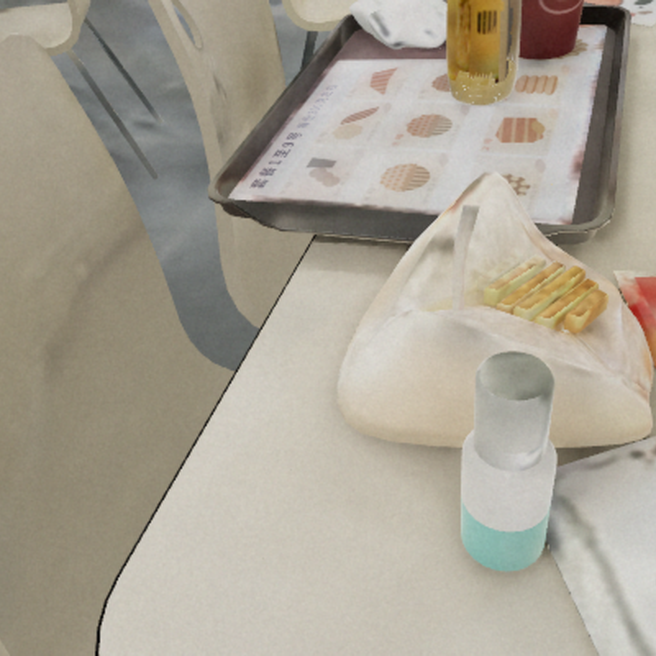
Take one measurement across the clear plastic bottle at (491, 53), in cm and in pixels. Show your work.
Physical size: about 6.0 cm
Endpoints: (446, 53), (519, 53)
Size in the image = 519 - 446 = 73 px
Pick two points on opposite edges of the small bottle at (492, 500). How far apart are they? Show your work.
Physical size: about 3.5 cm
Endpoints: (461, 496), (549, 508)
Size in the image = sqrt((549 - 461)^2 + (508 - 496)^2) = 89 px
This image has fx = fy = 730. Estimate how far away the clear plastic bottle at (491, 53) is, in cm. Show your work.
Depth = focal length * physical size / size in the image = 730 * 6.0 / 73 = 60.0 cm
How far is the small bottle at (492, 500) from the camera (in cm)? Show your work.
Depth = focal length * physical size / size in the image = 730 * 3.5 / 89 = 28.7 cm
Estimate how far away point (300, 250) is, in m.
1.08
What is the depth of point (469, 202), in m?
0.43
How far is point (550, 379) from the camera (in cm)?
26.0
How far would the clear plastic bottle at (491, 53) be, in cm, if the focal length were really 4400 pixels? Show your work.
Depth = focal length * physical size / size in the image = 4400 * 6.0 / 73 = 361.6 cm
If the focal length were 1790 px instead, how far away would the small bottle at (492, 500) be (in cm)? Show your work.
Depth = focal length * physical size / size in the image = 1790 * 3.5 / 89 = 70.4 cm
